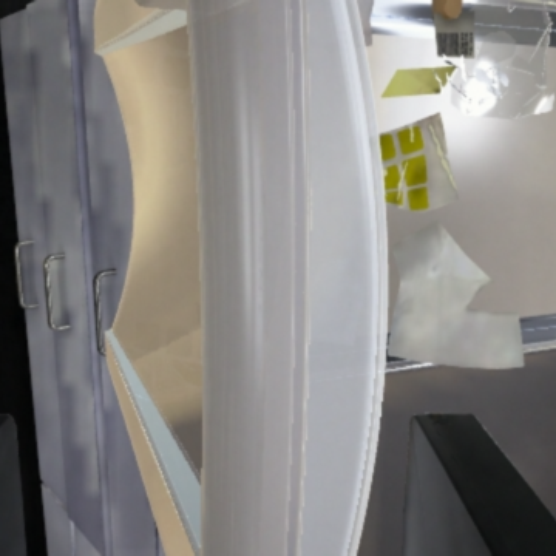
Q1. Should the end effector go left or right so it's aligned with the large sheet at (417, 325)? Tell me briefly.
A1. Right, I think.

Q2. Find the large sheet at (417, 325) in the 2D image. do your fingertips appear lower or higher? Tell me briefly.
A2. In the 2D image, the fingertips appear lower than the large sheet at (417, 325).

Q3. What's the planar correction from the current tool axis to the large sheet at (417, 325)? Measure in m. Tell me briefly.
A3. Shift 0.113 m to the right and 0.083 m down.

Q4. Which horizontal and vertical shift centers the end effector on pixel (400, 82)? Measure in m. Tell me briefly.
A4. I'd say 0.092 m to the right and 0.070 m up.

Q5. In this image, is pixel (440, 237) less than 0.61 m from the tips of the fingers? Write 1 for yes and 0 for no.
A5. 1

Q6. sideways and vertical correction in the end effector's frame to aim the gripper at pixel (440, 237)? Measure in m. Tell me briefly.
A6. It's 0.126 m to the right and 0.025 m down.

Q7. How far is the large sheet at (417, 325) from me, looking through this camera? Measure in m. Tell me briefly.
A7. 0.430 m.

